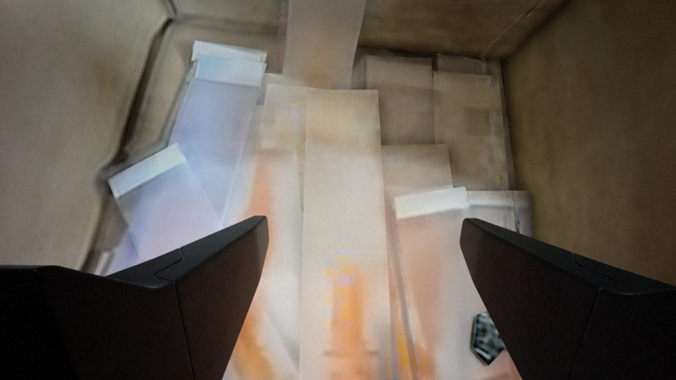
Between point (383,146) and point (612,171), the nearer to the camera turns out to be point (612,171).
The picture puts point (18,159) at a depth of one hundred thirty-one millimetres.
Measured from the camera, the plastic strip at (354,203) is one hundred eighty-two millimetres away.
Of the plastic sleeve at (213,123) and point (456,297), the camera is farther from the plastic sleeve at (213,123).
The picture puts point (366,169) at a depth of one hundred eighty-eight millimetres.
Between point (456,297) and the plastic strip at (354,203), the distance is seventy-four millimetres.
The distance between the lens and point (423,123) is two hundred twelve millimetres.
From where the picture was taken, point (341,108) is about two hundred millimetres away.
